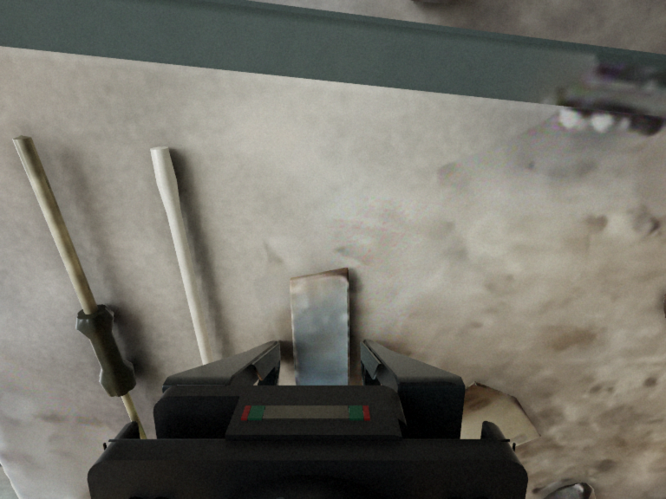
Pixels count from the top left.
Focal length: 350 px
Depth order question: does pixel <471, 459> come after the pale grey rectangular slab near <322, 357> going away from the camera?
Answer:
no
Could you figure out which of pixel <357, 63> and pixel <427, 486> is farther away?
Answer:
pixel <357, 63>
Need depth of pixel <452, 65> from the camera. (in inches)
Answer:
5.2
